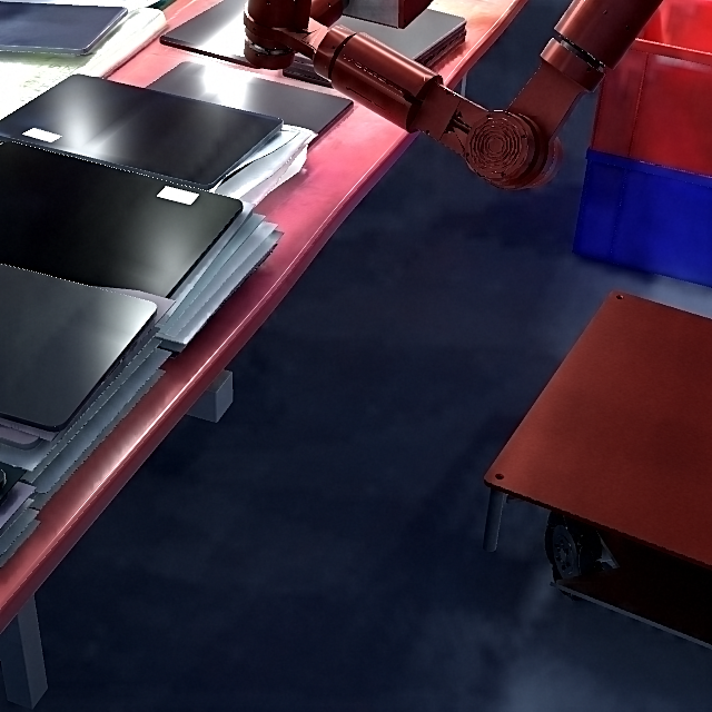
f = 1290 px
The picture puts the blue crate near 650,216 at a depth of 2.7 m.
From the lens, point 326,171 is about 1.5 m away.
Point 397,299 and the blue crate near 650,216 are 0.6 m apart.
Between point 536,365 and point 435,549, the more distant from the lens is point 536,365.
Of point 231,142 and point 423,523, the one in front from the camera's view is point 231,142.
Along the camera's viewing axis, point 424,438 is 2.3 m out.
